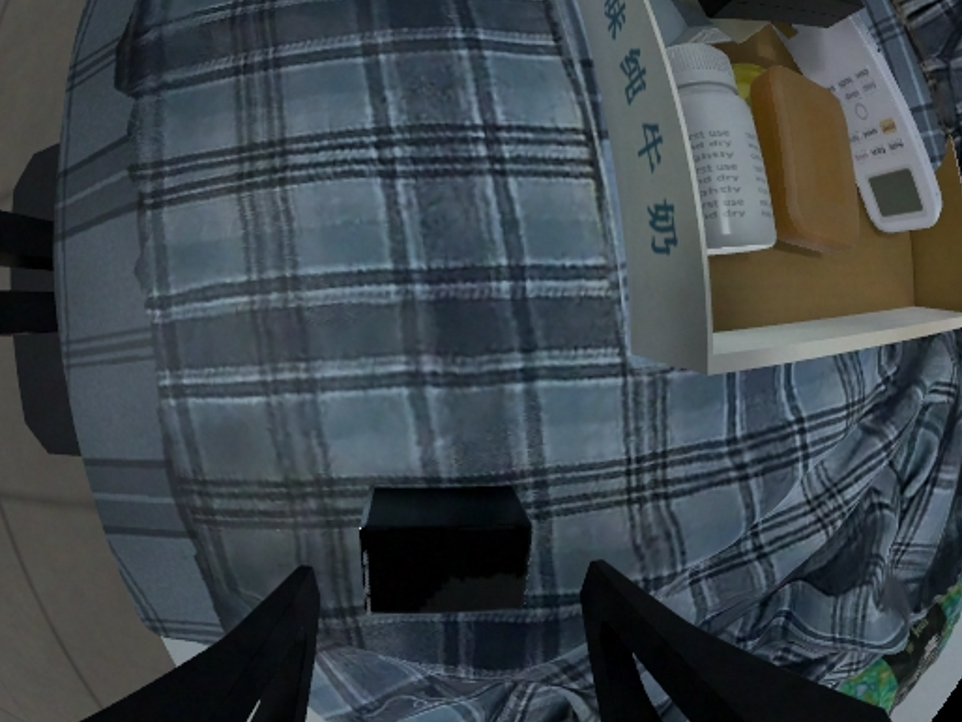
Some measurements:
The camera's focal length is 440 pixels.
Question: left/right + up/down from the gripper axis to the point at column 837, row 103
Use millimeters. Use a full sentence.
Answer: Depth aside, aligning with the point at column 837, row 103 needs a move of 140 millimeters right and 134 millimeters up.

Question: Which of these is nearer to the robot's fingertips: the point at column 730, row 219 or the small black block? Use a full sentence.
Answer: If you compare the point at column 730, row 219 and the small black block, the one nearest the gripper jaws is the small black block.

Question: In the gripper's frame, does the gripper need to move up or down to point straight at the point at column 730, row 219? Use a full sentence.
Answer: For pointing at the point at column 730, row 219, the required vertical shift in the end effector's frame is up.

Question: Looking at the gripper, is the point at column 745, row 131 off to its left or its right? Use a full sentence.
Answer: In the photo, the point at column 745, row 131 is found to the right of the gripper.

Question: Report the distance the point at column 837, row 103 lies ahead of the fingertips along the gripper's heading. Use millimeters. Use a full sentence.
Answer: The fingertips would draw level with the point at column 837, row 103 after a forward move of 45 millimeters.

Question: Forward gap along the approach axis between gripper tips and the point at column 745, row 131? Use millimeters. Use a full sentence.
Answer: Along where the gripper points, the separation between its tips and the point at column 745, row 131 is 30 millimeters.

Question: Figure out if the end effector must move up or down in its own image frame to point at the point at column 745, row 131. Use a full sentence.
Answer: To point straight at the point at column 745, row 131, the robot's hand shifts in its camera picture up.

